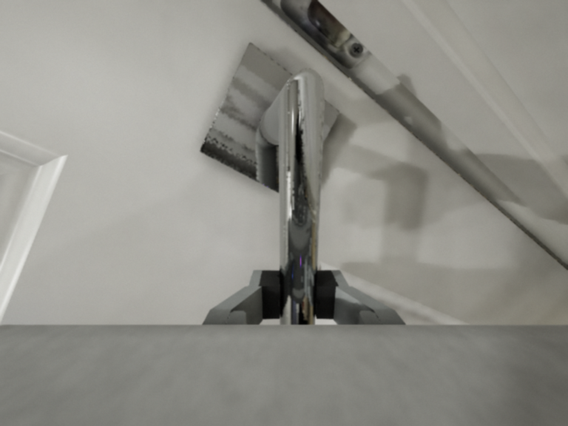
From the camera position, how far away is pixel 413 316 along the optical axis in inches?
8.68

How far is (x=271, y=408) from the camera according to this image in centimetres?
3.5

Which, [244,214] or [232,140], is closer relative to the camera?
[232,140]

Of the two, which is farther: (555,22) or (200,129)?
(200,129)

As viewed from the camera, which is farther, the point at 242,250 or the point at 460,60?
the point at 242,250

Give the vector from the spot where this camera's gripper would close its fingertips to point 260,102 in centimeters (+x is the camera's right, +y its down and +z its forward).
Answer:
(-2.0, -10.3, 0.4)

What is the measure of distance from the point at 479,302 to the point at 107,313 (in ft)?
1.225

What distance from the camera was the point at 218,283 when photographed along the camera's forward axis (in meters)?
0.141

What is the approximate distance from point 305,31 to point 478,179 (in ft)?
0.661

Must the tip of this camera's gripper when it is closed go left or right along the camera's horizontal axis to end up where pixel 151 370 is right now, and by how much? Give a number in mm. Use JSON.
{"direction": "left", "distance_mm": 36}

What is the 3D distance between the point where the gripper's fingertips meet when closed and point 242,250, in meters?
0.051

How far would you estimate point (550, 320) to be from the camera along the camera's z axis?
0.953ft

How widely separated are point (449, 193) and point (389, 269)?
91 millimetres

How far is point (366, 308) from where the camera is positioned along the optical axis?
0.239ft

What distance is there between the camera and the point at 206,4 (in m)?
0.103

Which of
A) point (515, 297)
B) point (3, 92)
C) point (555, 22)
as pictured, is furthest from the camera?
point (515, 297)

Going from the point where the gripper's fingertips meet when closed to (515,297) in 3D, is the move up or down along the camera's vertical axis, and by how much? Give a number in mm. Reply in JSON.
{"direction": "down", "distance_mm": 74}

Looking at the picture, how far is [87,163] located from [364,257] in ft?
0.670

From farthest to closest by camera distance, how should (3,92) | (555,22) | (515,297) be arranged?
(515,297) → (3,92) → (555,22)

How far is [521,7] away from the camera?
0.066m

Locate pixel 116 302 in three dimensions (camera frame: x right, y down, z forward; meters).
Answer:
(-0.111, 0.059, 0.126)

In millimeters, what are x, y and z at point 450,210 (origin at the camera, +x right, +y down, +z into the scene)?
(161, -3, 184)

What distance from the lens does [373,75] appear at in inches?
5.06

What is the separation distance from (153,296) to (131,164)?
0.291 feet

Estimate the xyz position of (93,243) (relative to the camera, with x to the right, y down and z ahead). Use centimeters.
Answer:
(-11.5, 1.9, 11.5)

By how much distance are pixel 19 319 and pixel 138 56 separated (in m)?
0.169

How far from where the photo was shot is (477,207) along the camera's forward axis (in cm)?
19.3
